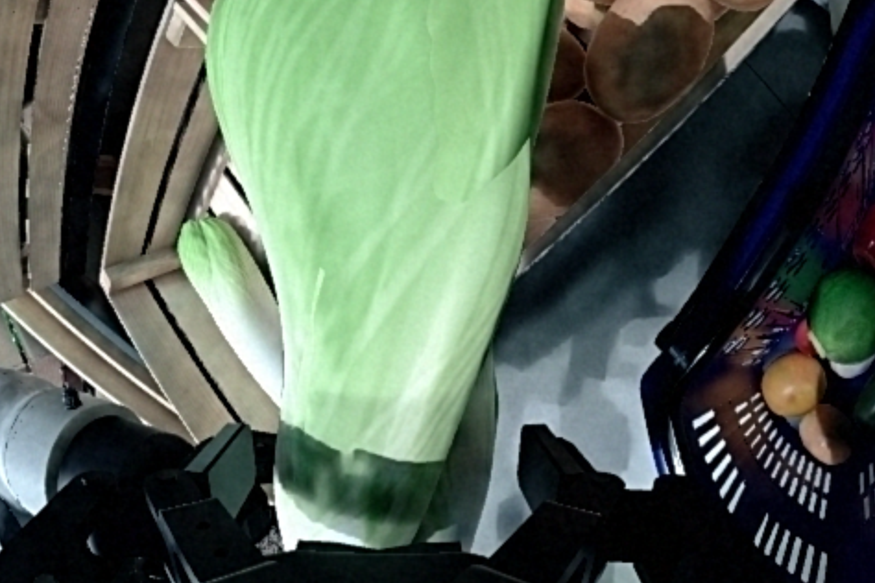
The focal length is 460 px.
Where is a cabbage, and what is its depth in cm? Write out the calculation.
Pixel: (224, 249)
Endpoints: (217, 323), (269, 291)
Size in pixels = √((269 - 217)² + (323 - 291)²) = 61 px
Actual size ≈ 7.3 cm
Depth = focal length × actual size / size in pixels = 460 × 7.3 / 61 = 55.0 cm
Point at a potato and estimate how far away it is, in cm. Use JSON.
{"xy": [676, 32], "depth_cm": 15.6}
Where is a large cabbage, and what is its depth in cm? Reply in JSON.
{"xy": [405, 15], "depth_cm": 8.5}
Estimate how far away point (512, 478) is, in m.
0.80
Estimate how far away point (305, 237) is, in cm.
10.7
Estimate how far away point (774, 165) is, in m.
0.22
